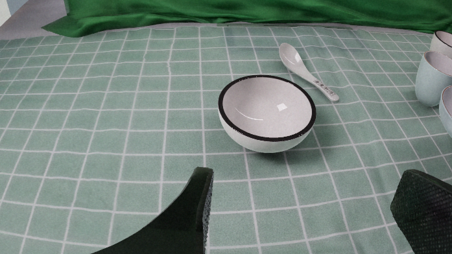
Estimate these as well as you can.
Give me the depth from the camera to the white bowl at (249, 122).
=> 37.3 cm
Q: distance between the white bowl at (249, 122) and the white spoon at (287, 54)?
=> 17.1 cm
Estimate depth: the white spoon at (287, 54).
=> 48.7 cm
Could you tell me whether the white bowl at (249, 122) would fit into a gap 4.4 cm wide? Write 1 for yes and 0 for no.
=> 0
